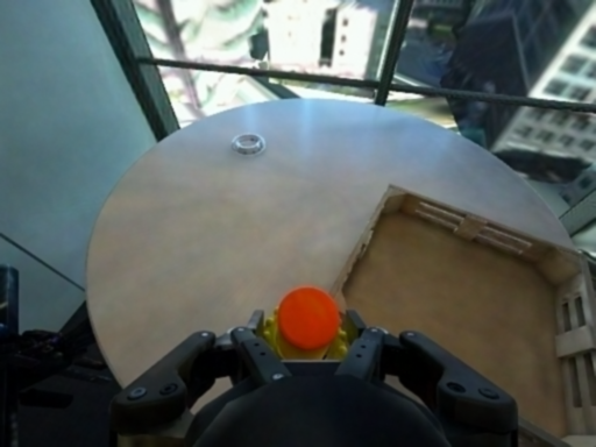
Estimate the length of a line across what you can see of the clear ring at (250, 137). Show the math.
Actual span ~ 8.0 cm
Opposite edges: (231, 144), (265, 144)
Apparent span = 265 - 231 = 34 px
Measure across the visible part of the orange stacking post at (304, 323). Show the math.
Actual span ~ 3.8 cm
Opposite edges: (277, 323), (338, 323)
Apparent span = 338 - 277 = 61 px
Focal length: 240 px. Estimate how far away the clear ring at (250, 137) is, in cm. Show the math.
Depth = focal length * actual span / apparent span = 240 * 8.0 / 34 = 56.5 cm
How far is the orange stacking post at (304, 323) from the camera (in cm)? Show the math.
Depth = focal length * actual span / apparent span = 240 * 3.8 / 61 = 15.0 cm
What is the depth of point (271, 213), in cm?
47.0
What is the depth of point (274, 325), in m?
0.191
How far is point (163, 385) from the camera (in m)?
0.090
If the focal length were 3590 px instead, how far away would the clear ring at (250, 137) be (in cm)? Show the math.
Depth = focal length * actual span / apparent span = 3590 * 8.0 / 34 = 844.7 cm
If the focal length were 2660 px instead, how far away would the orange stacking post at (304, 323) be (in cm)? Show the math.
Depth = focal length * actual span / apparent span = 2660 * 3.8 / 61 = 165.7 cm
